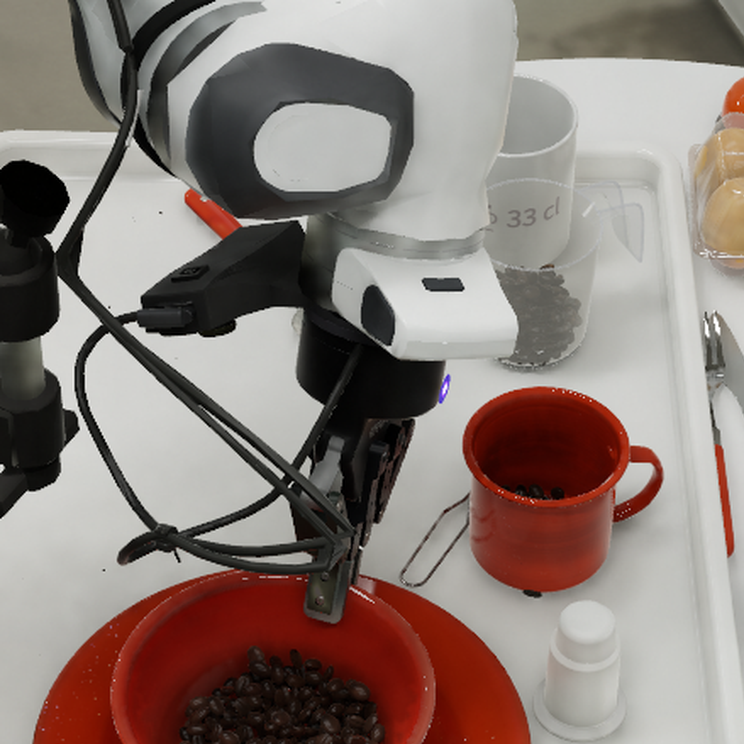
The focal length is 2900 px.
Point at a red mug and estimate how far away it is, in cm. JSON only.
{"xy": [526, 421], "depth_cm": 161.9}
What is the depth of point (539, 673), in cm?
156.8
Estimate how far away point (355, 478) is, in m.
1.46
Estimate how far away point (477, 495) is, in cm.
158.5
